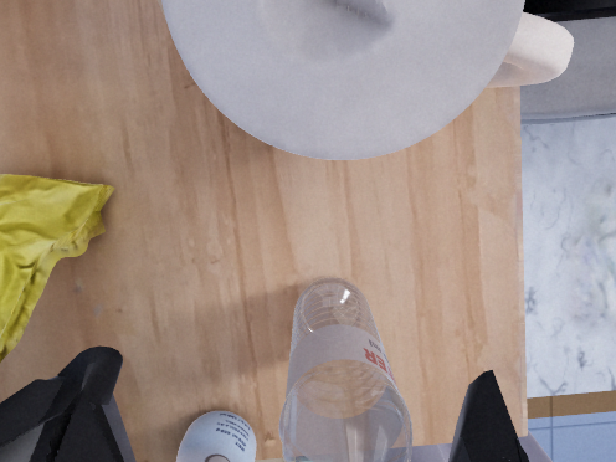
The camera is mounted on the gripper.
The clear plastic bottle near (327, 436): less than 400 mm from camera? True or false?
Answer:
True
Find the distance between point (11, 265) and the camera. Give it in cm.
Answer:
27.8 cm
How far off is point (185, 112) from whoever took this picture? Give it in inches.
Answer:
14.2 in
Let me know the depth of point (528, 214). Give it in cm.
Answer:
110.9 cm
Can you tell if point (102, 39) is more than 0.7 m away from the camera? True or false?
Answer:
False
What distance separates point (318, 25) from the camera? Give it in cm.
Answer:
17.4 cm
